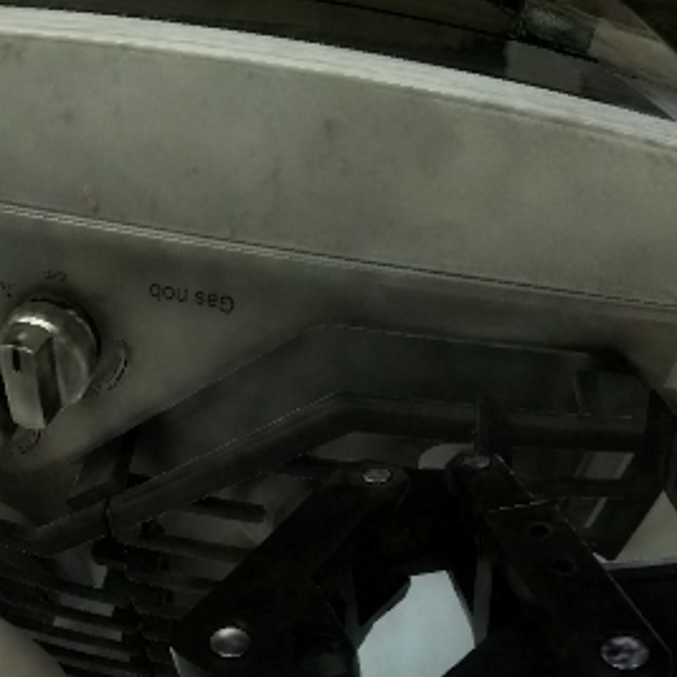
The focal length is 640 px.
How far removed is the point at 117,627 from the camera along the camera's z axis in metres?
0.347

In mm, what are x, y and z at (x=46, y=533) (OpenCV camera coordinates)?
(-148, 101, 293)

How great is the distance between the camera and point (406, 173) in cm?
21.9

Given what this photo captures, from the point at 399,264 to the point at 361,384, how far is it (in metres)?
0.081

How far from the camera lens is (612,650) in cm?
6.4

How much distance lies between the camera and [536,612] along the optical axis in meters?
0.076

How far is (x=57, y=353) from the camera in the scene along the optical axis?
233mm

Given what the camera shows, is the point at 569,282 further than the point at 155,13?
No

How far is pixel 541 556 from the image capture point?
84mm

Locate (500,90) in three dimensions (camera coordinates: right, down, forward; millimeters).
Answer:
(59, -92, 218)

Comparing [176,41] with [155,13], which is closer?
[176,41]

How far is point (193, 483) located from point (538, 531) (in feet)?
0.625

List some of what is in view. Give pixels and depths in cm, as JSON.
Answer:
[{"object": "oven door", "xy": [518, 6], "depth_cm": 37.7}]

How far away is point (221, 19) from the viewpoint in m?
0.283

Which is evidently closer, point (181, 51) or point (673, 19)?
point (181, 51)

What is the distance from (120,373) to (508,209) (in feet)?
0.573

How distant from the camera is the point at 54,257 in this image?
24.0 centimetres

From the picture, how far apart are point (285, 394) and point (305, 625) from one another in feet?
0.760
